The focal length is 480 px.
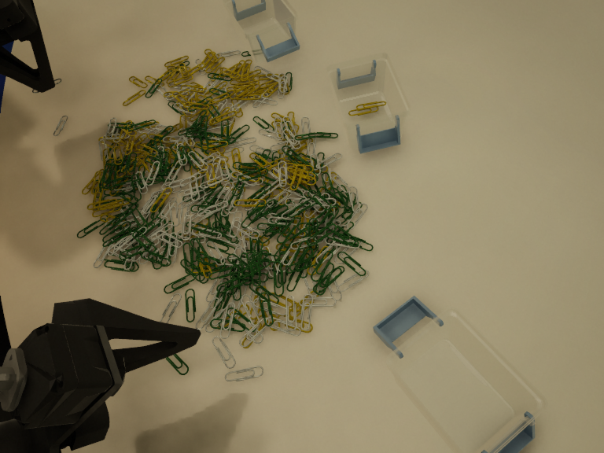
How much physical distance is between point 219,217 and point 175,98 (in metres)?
0.165

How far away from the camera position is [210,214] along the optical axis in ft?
1.379

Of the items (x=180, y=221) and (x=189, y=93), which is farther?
(x=189, y=93)

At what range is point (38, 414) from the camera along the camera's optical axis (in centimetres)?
15.0

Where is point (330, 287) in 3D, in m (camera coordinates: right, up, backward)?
(0.022, -0.048, -0.372)

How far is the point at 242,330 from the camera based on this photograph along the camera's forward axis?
0.362m

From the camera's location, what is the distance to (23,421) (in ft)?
0.490

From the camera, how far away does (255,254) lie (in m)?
0.387

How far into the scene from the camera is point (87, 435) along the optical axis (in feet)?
0.694

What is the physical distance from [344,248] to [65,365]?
0.262 metres

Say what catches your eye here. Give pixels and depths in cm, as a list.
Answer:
- clear box (505,416): 30.9 cm

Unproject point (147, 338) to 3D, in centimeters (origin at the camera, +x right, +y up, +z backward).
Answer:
(-8.9, -6.5, -27.5)

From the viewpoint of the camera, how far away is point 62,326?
6.35 inches

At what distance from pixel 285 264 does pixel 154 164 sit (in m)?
0.173

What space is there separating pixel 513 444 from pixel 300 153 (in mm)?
285

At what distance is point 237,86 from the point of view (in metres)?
0.504

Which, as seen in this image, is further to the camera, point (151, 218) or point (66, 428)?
point (151, 218)

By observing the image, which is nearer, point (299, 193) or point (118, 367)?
point (118, 367)
